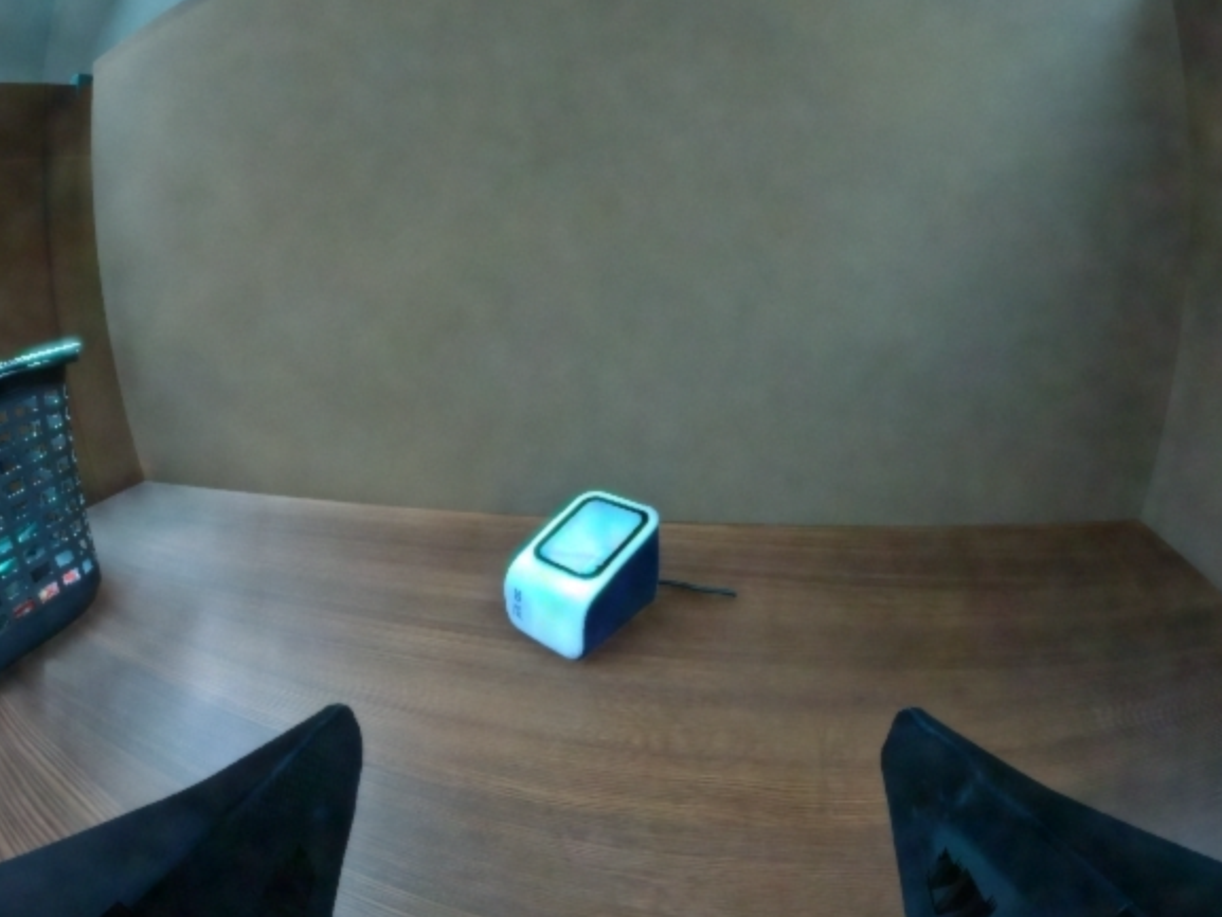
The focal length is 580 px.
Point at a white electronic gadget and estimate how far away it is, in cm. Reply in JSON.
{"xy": [608, 568], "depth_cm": 42.3}
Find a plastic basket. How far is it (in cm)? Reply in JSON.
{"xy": [45, 623], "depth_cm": 34.2}
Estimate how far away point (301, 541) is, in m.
0.604
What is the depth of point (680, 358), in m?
0.585
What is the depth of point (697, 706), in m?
0.369
